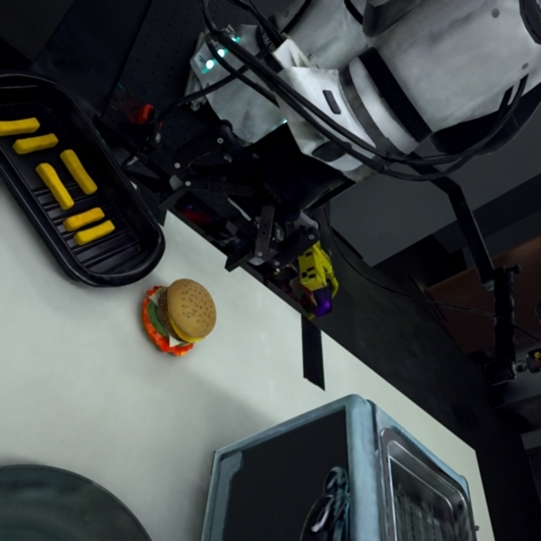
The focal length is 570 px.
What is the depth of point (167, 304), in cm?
59.3
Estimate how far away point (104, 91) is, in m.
0.75
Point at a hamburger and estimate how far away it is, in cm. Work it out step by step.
Location: (188, 320)
Edge pixels: (148, 337), (206, 288)
Size in pixels = sqrt((206 - 148)^2 + (337 - 288)^2) = 76 px
True size: about 8.0 cm
Distance = focal length * true size / size in pixels = 570 * 8.0 / 76 = 60.0 cm
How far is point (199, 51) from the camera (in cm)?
86.2
